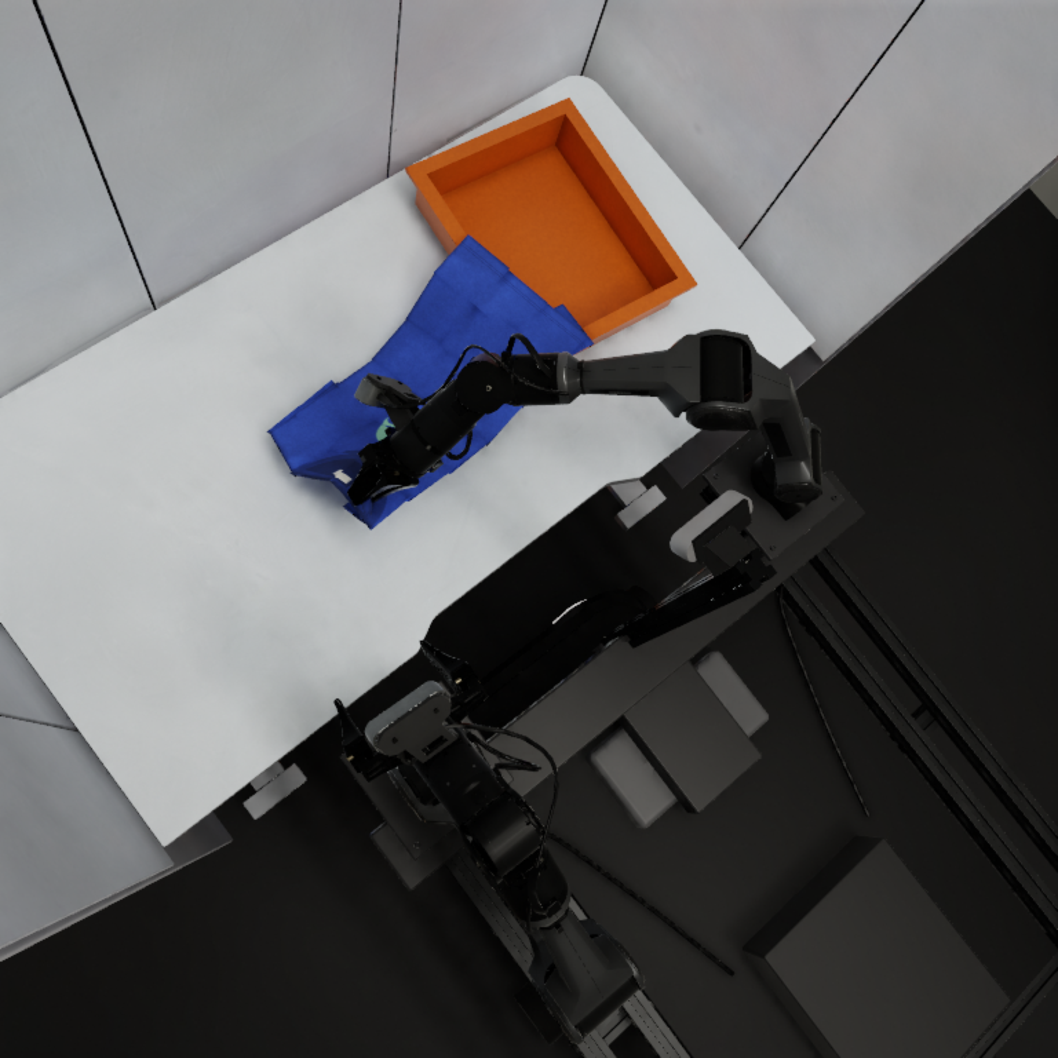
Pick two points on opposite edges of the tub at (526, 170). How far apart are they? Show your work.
Real span ≈ 35.9 cm
Opposite edges: (480, 135), (617, 333)
Span in the image = sqrt((617 - 480)^2 + (333 - 135)^2) = 241 px
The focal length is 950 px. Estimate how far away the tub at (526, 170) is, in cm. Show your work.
Distance from the camera = focal length * real span / span in the image = 950 * 35.9 / 241 = 141.5 cm
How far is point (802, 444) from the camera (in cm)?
115.5
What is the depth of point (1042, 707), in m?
2.218
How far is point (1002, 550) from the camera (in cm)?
230.7
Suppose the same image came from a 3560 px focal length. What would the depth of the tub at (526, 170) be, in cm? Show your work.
Distance from the camera = focal length * real span / span in the image = 3560 * 35.9 / 241 = 530.3 cm
